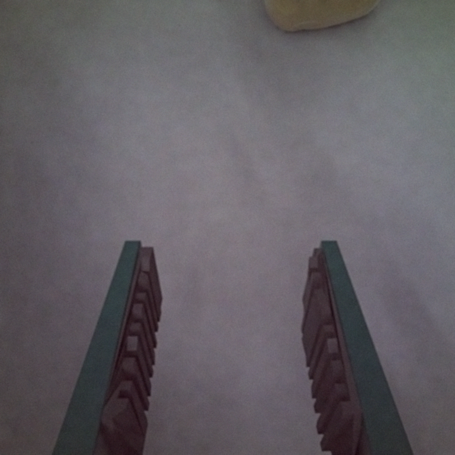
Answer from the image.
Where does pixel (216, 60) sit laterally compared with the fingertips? 0.008 m left
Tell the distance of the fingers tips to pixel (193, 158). 0.172 m
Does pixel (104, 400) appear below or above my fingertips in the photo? Below
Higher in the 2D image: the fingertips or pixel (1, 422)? The fingertips
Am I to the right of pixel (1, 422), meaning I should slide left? Yes
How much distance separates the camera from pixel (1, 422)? 0.262 m
